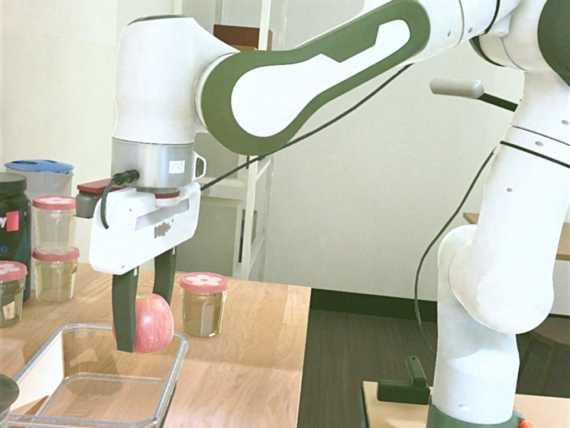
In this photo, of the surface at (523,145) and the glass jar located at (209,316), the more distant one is the glass jar located at (209,316).
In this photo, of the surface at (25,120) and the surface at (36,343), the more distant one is the surface at (25,120).
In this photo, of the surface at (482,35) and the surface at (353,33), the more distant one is the surface at (482,35).
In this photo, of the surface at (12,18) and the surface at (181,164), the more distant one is the surface at (12,18).
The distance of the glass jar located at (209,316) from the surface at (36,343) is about 280 millimeters.
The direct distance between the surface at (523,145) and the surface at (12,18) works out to 1030 millimeters.
